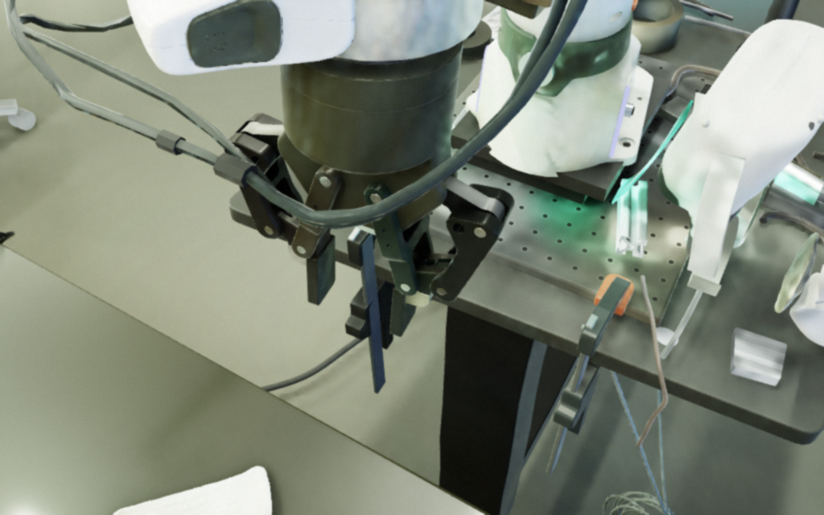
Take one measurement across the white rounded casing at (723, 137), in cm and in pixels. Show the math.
Real span ≈ 7.6 cm
Endpoints: (689, 116), (780, 172)
Span in pixels = √((780 - 689)² + (172 - 116)²) = 107 px
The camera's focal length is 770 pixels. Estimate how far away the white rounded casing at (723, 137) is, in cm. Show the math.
Distance = focal length · real span / span in pixels = 770 · 7.6 / 107 = 54.7 cm
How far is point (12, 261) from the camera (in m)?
0.879
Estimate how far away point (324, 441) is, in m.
0.723
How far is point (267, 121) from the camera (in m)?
0.375
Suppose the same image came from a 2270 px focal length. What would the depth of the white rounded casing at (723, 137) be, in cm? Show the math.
Distance = focal length · real span / span in pixels = 2270 · 7.6 / 107 = 161.2 cm
